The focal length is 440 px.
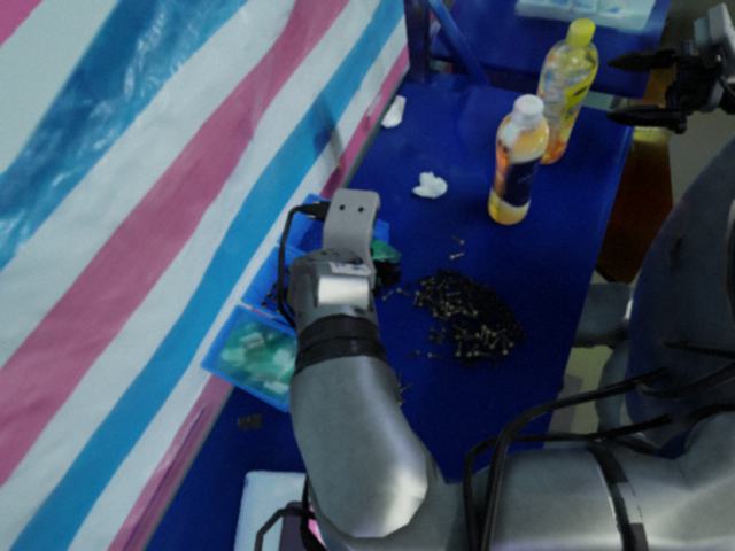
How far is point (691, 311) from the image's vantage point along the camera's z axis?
255mm

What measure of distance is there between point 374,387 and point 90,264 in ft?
1.075

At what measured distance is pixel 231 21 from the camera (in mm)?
477

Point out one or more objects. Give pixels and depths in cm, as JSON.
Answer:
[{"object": "bottle", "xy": [518, 144], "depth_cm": 48.3}, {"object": "blue bin", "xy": [238, 311], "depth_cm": 60.0}]

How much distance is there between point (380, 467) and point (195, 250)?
401mm

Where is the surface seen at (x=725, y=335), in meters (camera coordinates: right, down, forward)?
(0.190, 0.032, 0.233)

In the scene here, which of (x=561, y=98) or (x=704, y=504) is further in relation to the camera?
(x=561, y=98)

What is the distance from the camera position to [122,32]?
1.243 ft

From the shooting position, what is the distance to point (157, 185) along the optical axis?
46.3 cm

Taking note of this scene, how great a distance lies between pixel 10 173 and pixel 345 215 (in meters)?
0.272

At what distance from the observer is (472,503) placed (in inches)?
8.14

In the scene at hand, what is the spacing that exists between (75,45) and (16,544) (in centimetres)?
46.9

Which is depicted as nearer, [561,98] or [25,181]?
[25,181]

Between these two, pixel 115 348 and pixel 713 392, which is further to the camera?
pixel 115 348

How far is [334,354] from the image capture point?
26.5 cm

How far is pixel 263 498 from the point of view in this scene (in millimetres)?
491

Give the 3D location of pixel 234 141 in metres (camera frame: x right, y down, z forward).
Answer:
(-0.164, -0.165, 0.542)

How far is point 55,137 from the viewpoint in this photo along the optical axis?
1.172ft
